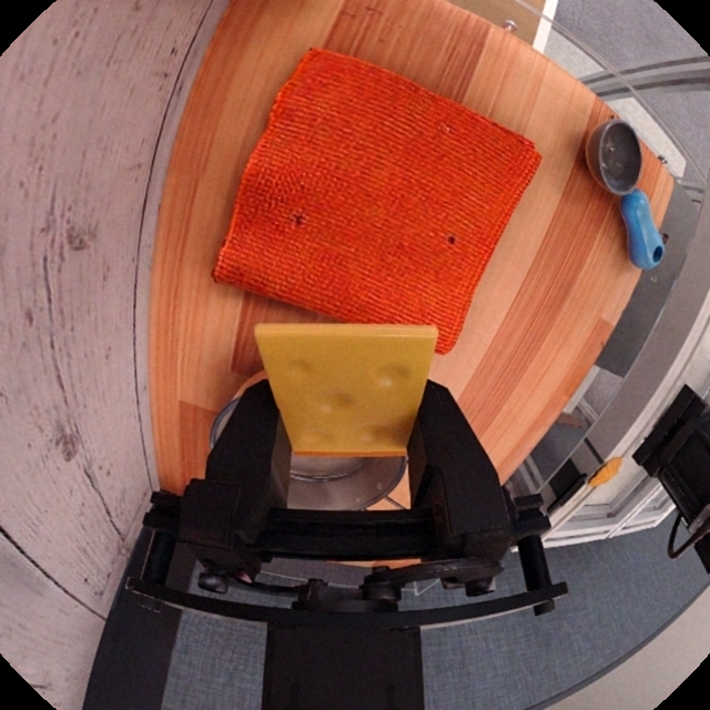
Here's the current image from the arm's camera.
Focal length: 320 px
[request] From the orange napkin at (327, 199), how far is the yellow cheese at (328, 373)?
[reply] 7.6 centimetres
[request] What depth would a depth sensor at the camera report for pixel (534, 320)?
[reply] 14.6 centimetres
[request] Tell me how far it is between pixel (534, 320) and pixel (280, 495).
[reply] 14.2 centimetres
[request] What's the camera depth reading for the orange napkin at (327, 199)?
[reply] 11.2 centimetres
